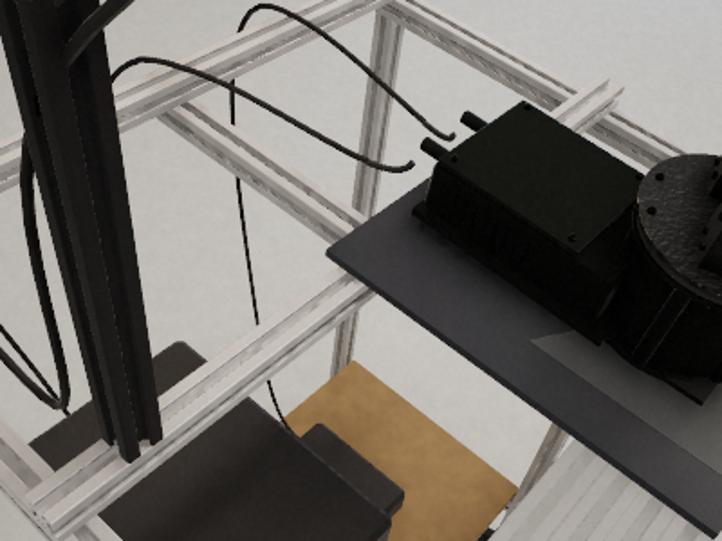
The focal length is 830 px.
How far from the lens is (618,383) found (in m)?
0.424

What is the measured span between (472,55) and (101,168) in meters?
0.489

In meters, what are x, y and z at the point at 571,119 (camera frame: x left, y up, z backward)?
(-0.150, 0.107, -0.592)

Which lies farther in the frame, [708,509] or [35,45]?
[708,509]

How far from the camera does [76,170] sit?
25.2 centimetres

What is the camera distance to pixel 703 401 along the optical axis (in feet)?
1.368

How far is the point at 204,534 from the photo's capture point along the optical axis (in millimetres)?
605

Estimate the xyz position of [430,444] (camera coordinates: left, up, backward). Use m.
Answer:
(-0.088, -0.219, -1.027)

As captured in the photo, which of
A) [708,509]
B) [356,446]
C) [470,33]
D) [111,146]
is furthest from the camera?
[356,446]

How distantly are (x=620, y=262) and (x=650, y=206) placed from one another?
4.0cm

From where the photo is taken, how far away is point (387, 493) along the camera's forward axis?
3.062ft

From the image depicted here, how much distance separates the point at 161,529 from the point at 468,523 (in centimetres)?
45.9

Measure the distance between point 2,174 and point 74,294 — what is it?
24.6 cm

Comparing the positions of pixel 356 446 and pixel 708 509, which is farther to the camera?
pixel 356 446

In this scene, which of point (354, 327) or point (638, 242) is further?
point (354, 327)

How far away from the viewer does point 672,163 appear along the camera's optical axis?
0.427 metres

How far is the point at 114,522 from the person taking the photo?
605 millimetres

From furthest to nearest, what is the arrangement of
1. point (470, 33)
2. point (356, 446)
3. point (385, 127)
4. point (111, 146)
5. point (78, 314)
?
1. point (356, 446)
2. point (385, 127)
3. point (470, 33)
4. point (78, 314)
5. point (111, 146)

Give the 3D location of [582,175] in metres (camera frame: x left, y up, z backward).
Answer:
(-0.124, 0.053, -0.465)

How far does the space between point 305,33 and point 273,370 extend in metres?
0.325

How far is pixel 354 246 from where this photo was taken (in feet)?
1.553

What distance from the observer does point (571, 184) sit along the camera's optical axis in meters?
0.458

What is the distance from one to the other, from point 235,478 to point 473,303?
0.284 m
